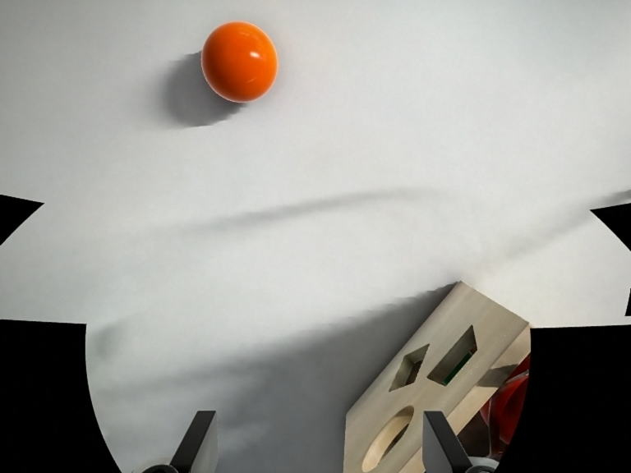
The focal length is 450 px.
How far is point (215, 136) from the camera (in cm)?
34.6
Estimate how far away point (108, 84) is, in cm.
34.5
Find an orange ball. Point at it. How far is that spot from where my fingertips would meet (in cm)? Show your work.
Where the fingertips would meet: at (318, 422), depth ≈ 18.2 cm
Orange ball: at (239, 75), depth ≈ 29.5 cm
Forward = object depth − fingertip depth = 29.5 − 18.2 = 11.3 cm
Right of the fingertips ≈ -5.1 cm
Down from the fingertips ≈ -18.1 cm
Distance = √(forward² + right² + down²) = √(11.3² + (-5.1)² + (-18.1)²) = 21.9 cm
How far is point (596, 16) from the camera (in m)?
0.327
